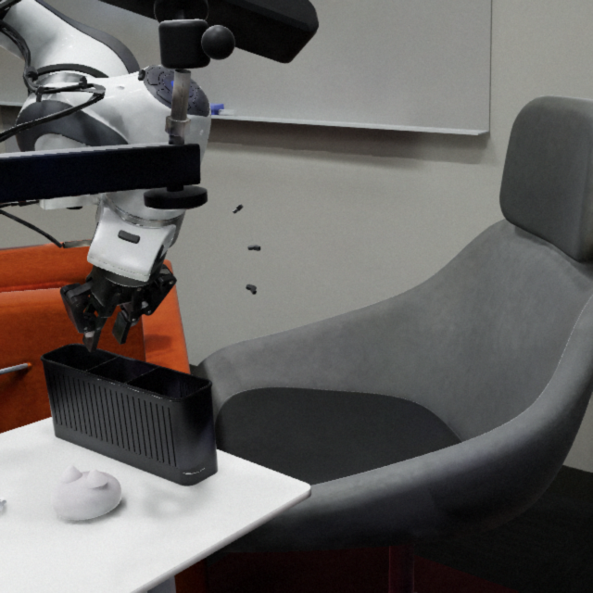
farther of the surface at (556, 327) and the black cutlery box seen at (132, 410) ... The surface at (556, 327).
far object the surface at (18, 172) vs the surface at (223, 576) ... The surface at (223, 576).
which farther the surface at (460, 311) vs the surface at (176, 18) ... The surface at (460, 311).
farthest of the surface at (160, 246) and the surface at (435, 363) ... The surface at (435, 363).
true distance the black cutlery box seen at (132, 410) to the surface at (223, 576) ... 1.12 metres.
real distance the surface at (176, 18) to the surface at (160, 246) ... 0.46 metres.
